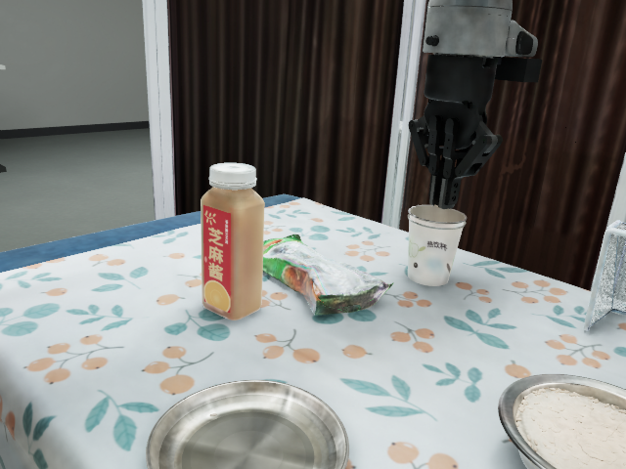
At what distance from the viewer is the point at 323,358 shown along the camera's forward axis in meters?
0.498

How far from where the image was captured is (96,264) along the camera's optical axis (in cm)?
66.8

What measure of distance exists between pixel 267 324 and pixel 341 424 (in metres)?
0.181

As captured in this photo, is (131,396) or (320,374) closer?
(131,396)

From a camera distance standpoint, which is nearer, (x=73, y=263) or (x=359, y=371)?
(x=359, y=371)

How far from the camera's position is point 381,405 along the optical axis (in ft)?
1.433

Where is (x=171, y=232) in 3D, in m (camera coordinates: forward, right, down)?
(0.794, -0.210, -0.004)

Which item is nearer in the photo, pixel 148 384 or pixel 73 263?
pixel 148 384

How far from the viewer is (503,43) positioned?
56.0 cm

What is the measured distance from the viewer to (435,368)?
49.3 cm

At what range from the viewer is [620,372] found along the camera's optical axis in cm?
50.6

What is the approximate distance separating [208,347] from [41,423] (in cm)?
15.0

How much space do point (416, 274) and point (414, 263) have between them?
0.046 ft

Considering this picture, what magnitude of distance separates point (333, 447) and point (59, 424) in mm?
203

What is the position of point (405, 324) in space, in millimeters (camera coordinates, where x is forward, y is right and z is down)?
(569, 98, 96)

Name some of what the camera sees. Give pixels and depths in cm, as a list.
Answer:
- brown drink bottle (234, 256): 52.8 cm
- white paper cup (437, 245): 64.2 cm
- white mesh rack (606, 244): 53.9 cm
- metal bowl (506, 413): 37.6 cm

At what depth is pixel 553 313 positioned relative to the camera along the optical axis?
2.021 ft

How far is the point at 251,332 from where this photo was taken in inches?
20.98
